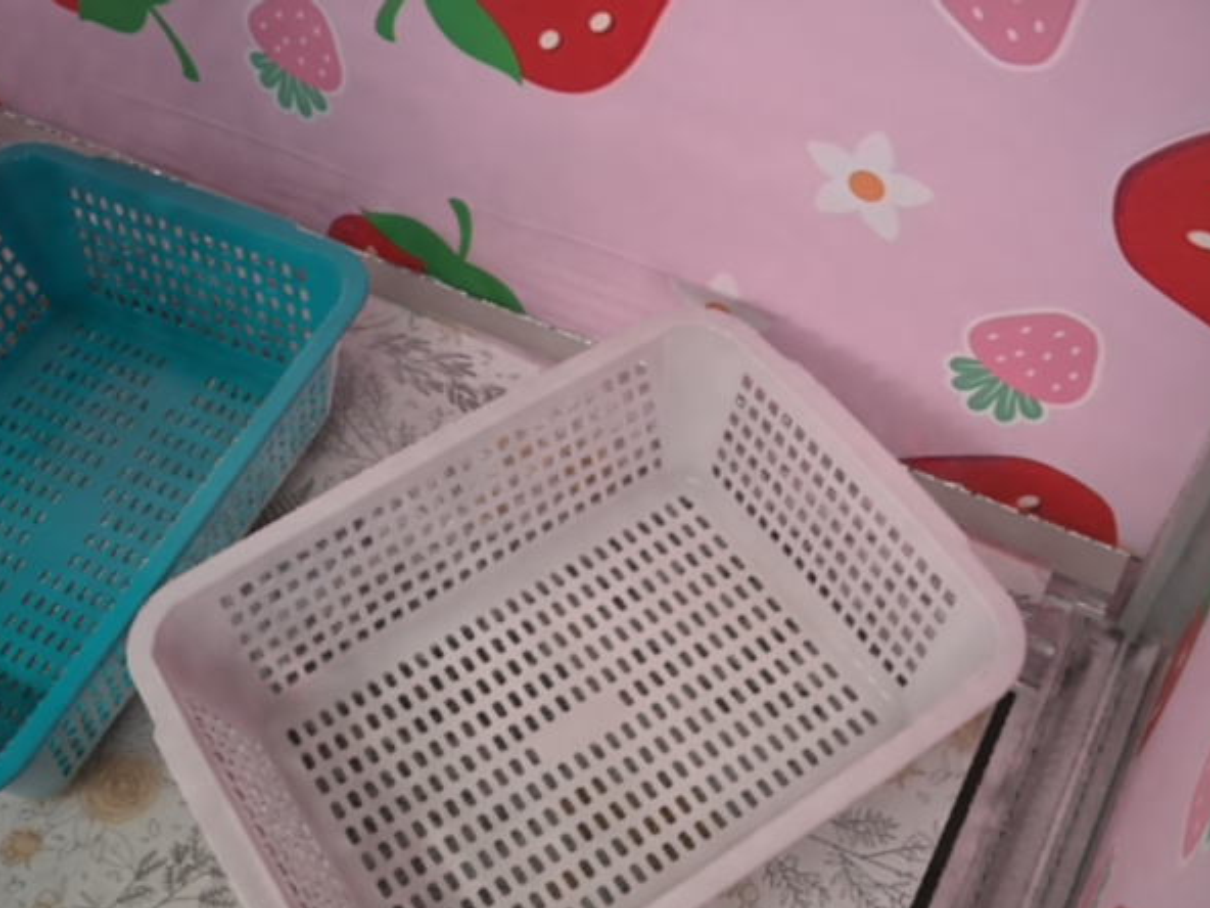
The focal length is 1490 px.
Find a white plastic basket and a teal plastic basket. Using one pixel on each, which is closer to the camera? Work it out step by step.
White plastic basket: pixel (172, 653), depth ~ 69.4 cm
Teal plastic basket: pixel (19, 183), depth ~ 87.4 cm
Comparison: 69.4 < 87.4
Answer: white plastic basket
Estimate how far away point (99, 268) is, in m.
0.905
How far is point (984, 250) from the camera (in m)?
0.708
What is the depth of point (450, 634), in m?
0.789
